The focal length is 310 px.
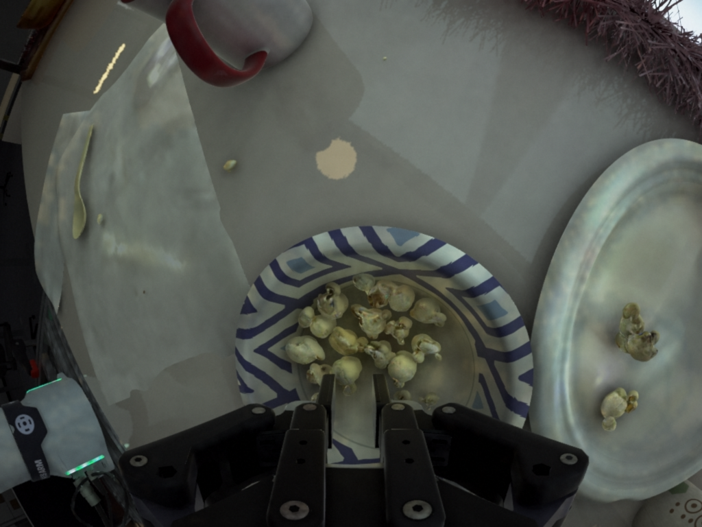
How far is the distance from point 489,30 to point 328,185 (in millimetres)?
143

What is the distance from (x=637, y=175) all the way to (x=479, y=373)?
12.9cm

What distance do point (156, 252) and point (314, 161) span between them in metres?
0.151

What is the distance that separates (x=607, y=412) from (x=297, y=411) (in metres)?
0.162

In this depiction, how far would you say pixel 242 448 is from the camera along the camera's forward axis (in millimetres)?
98

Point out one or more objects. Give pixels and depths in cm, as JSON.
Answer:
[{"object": "pale sheet", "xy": [51, 285], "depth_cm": 30.6}, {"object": "popcorn", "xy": [611, 406], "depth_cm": 11.4}]

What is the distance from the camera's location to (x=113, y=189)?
0.798 feet

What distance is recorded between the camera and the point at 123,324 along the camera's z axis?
0.238 m

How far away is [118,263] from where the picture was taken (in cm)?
23.8

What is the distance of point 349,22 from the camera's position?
16.8cm

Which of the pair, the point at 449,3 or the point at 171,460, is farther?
the point at 449,3

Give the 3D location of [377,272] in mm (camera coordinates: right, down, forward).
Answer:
(13, 4, 151)

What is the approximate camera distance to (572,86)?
0.419 ft

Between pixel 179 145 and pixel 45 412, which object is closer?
pixel 179 145

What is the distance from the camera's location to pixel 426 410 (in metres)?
0.157

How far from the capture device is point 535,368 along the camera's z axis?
0.122 meters

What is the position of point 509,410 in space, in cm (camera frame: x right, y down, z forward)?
(6.7, 6.2, 11.1)

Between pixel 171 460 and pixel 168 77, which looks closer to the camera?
pixel 171 460
